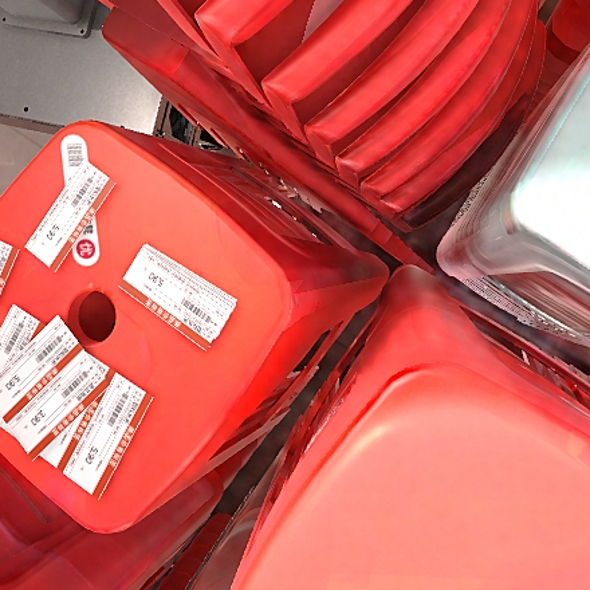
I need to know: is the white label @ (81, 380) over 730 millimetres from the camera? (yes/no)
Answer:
no
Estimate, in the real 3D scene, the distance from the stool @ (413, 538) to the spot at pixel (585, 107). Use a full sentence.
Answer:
The actual distance between the stool @ (413, 538) and the spot at pixel (585, 107) is close to 319 millimetres.
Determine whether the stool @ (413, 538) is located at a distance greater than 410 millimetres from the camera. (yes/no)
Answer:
no
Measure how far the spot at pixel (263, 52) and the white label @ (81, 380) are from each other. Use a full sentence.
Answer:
The Euclidean distance from the spot at pixel (263, 52) to the white label @ (81, 380) measures 303 millimetres.
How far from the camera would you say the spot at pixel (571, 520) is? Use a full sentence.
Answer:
The distance from the camera to the spot at pixel (571, 520) comes out to 272 millimetres.
